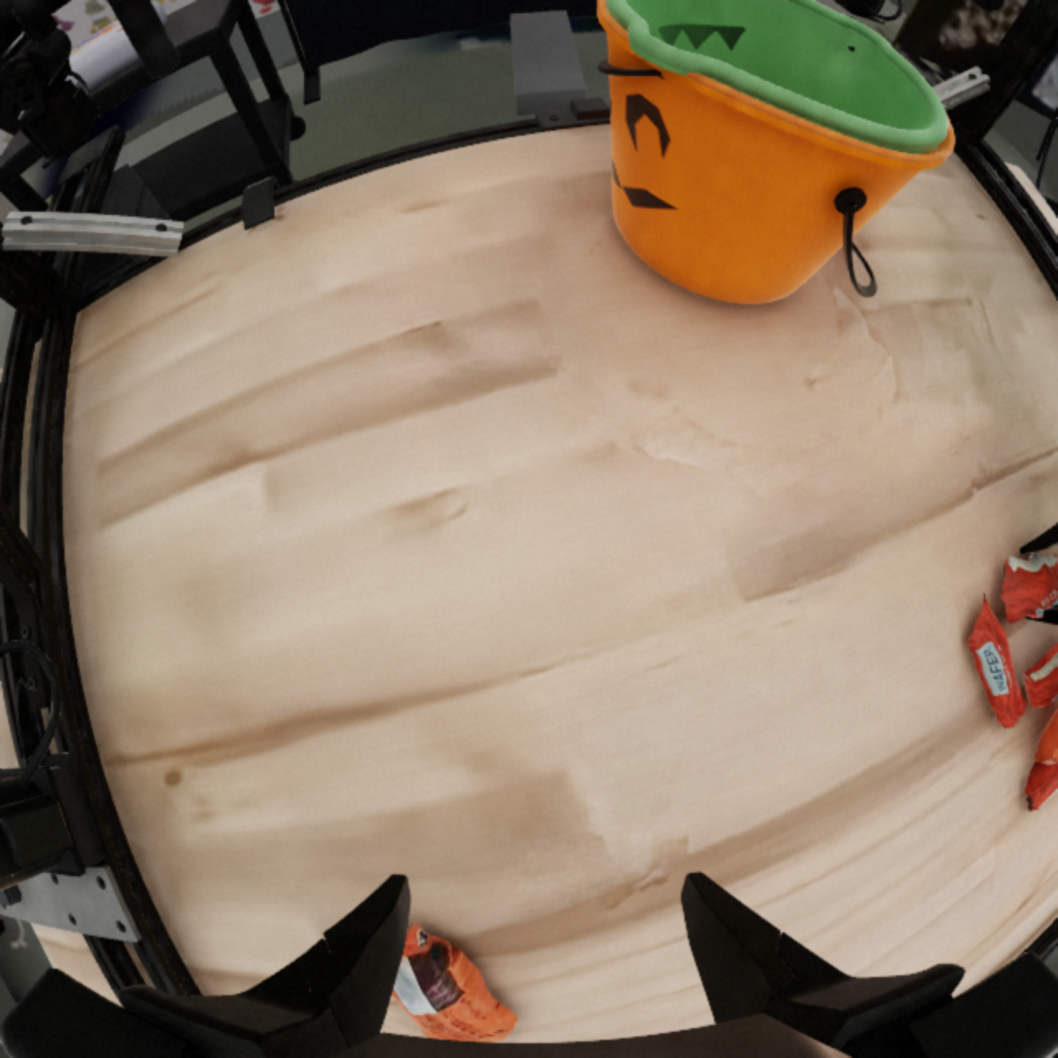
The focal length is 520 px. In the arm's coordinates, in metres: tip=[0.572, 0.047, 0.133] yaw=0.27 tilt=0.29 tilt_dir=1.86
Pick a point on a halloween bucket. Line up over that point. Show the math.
Halloween bucket: pixel (830, 80)
Spot straight below the gripper: (538, 785)
Offset right in the picture ~ 0.165 m
Offset up in the picture ~ 0.354 m
Picture right, in the arm's axes = (cos(yaw), sin(yaw)) = (cos(0.27), sin(0.27)) = (0.964, 0.267)
Picture up, in the arm's axes = (-sin(yaw), cos(yaw)) = (-0.267, 0.964)
Move = offset right * picture right + offset up * picture up = 0.165 * (0.964, 0.267) + 0.354 * (-0.267, 0.964) = (0.065, 0.385) m
Goal = tip + move = (0.572, 0.047) + (0.065, 0.385) = (0.637, 0.432) m
Length of the move = sqrt(0.065**2 + 0.385**2) = 0.390 m
Already lined up (within 0.02 m)? 0.390 >= 0.02, so no
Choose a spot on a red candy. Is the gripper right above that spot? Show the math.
Red candy: pixel (1029, 599)
Spot straight below the gripper: (538, 785)
Offset right in the picture ~ 0.298 m
Offset up in the picture ~ 0.071 m
Picture right, in the arm's axes = (cos(yaw), sin(yaw)) = (cos(0.27), sin(0.27)) = (0.964, 0.267)
Picture up, in the arm's axes = (-sin(yaw), cos(yaw)) = (-0.267, 0.964)
Move = offset right * picture right + offset up * picture up = 0.298 * (0.964, 0.267) + 0.071 * (-0.267, 0.964) = (0.268, 0.148) m
Goal = tip + move = (0.572, 0.047) + (0.268, 0.148) = (0.840, 0.195) m
Length of the move = sqrt(0.268**2 + 0.148**2) = 0.306 m
Lined up (within 0.02 m)? 0.306 >= 0.02, so no
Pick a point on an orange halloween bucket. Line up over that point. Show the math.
Orange halloween bucket: pixel (710, 162)
Spot straight below the gripper: (538, 785)
Offset right in the picture ~ 0.069 m
Offset up in the picture ~ 0.249 m
Picture right, in the arm's axes = (cos(yaw), sin(yaw)) = (cos(0.27), sin(0.27)) = (0.964, 0.267)
Picture up, in the arm's axes = (-sin(yaw), cos(yaw)) = (-0.267, 0.964)
Move = offset right * picture right + offset up * picture up = 0.069 * (0.964, 0.267) + 0.249 * (-0.267, 0.964) = (0.000, 0.258) m
Goal = tip + move = (0.572, 0.047) + (0.000, 0.258) = (0.572, 0.305) m
Length of the move = sqrt(0.000**2 + 0.258**2) = 0.258 m
Already lined up (within 0.02 m)? 0.258 >= 0.02, so no
